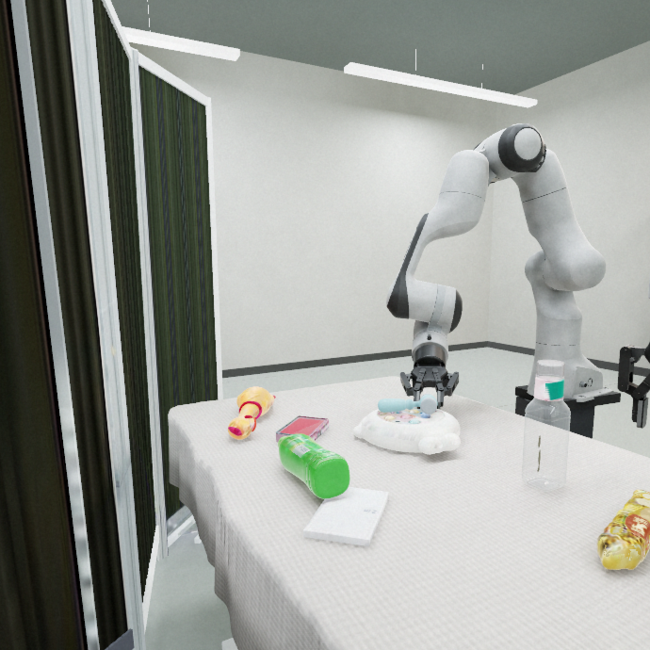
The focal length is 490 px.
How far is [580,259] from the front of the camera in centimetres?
113.7

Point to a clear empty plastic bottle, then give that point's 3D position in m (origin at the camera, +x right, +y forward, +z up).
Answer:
(536, 462), at (0.346, 0.768, -0.223)

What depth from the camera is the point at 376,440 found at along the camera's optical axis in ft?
3.186

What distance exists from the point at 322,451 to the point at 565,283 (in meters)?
0.776

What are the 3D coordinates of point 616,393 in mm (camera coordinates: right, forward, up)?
(778, 1261, -183)

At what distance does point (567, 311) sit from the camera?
1226mm

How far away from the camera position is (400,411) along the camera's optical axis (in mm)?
1053

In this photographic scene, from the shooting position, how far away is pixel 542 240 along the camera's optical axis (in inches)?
47.71

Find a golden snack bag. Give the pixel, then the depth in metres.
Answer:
[621,536], 0.569 metres

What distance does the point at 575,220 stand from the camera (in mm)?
1196

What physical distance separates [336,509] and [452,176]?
0.811m

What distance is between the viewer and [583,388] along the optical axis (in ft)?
4.085

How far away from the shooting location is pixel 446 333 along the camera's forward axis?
119.9 cm

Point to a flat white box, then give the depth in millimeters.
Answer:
(363, 514), 688 millimeters

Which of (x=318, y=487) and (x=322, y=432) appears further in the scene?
(x=322, y=432)

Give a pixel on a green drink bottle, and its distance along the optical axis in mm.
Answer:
(326,477), 739 mm

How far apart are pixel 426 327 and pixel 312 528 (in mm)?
669

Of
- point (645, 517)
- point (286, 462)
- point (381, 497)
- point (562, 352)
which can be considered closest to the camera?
point (645, 517)

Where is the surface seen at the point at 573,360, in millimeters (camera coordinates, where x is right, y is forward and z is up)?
(642, 1230, -93)

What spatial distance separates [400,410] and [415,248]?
396mm

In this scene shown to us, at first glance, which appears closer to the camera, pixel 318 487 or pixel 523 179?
pixel 318 487

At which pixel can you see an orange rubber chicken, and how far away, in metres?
(252,403), 1.157 metres
